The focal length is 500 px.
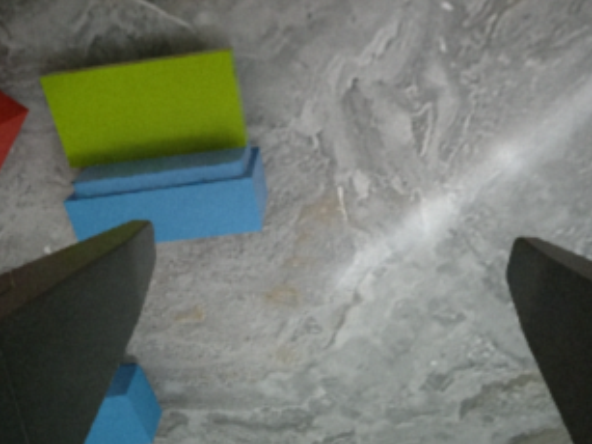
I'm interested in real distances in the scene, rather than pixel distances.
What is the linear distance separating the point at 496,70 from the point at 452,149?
3.0 centimetres

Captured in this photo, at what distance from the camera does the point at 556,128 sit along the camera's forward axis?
0.599 feet

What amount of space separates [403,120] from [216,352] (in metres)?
0.133

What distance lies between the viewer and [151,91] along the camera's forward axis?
0.165 m

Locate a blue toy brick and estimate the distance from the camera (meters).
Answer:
(174, 209), 0.165 meters

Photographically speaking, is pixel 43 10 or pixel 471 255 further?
pixel 471 255

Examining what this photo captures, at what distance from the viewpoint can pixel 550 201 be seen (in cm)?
19.5

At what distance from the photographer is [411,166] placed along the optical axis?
0.190 metres

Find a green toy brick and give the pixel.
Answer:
(182, 111)

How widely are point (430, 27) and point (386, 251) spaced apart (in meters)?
0.085

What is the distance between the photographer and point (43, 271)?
0.252ft

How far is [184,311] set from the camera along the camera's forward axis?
222mm

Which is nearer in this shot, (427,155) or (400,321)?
(427,155)

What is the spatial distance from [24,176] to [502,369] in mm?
222

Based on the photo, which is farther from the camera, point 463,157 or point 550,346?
point 463,157

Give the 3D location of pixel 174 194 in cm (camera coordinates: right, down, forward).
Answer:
(-4.0, -0.9, 16.2)

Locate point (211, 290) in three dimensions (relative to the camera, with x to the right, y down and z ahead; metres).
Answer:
(-0.037, 0.030, 0.217)

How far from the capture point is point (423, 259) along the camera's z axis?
20.7 cm

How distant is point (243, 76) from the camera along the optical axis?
6.93 inches
